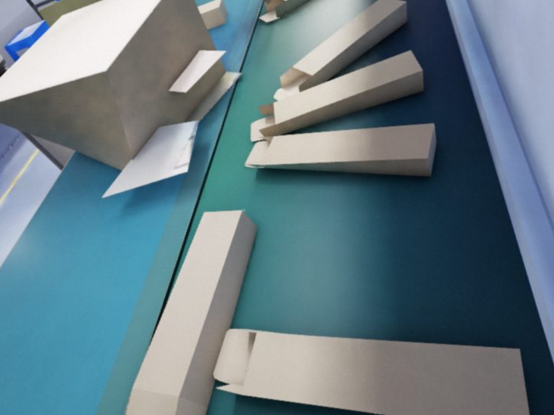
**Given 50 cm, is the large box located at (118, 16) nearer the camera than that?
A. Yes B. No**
B.

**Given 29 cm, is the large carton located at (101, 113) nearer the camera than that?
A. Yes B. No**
B.

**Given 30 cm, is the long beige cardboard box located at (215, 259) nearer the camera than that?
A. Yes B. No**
B.

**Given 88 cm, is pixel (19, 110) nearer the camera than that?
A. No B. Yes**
B.

